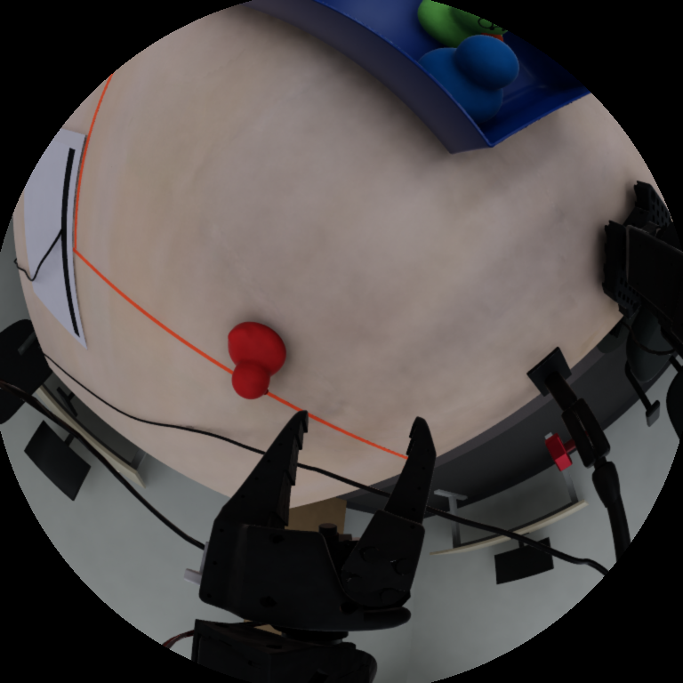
Input: What is the direct line distance between the surface at 277,449 and the red duck at 255,349 in inches?
Output: 3.1
Input: Compute the depth of the red duck at 255,349 in camera coordinates. Report lengths in inches.
Output: 6.1
Input: depth from camera for the surface at 263,348
Report lengths in inches.
Output: 6.2
Input: Of the surface at 338,315 and the surface at 303,96, which is a longer way from the camera?
Output: surface at 338,315
Input: Give the depth of the surface at 455,289 relative to the camera. Report lengths in inches.
Output: 5.4
Input: At what distance from the camera does the surface at 267,274 appear in inches?
Output: 5.7
